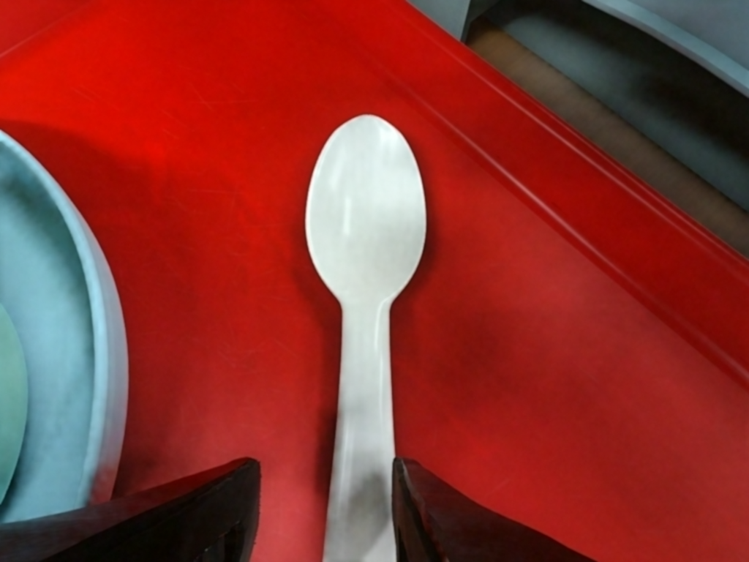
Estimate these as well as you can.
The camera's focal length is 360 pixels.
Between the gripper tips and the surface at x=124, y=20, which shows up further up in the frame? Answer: the surface at x=124, y=20
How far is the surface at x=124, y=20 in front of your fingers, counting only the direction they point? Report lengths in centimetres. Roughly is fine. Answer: 7 cm
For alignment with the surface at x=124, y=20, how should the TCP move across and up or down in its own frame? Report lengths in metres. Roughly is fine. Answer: left 0.08 m and up 0.14 m
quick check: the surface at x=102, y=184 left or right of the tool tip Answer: left
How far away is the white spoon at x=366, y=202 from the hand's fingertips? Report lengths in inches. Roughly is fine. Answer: 3 in
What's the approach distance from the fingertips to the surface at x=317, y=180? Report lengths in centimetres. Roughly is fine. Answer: 3 cm
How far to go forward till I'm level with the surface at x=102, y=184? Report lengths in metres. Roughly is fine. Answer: 0.04 m
